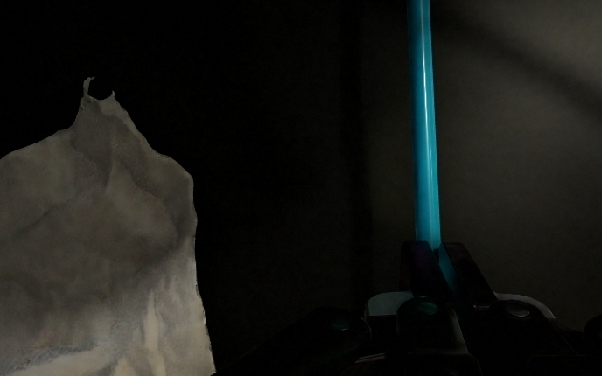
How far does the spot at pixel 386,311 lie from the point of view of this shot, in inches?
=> Roughly 5.3 inches from the viewpoint.
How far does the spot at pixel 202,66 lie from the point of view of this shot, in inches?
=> Roughly 8.9 inches from the viewpoint.
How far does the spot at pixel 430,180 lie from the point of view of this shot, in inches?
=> Roughly 6.8 inches from the viewpoint.
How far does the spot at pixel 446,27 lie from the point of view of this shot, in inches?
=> Roughly 8.8 inches from the viewpoint.
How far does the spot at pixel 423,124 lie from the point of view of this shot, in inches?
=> Roughly 6.9 inches from the viewpoint.
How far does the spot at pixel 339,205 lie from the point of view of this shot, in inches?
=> Roughly 8.4 inches from the viewpoint.
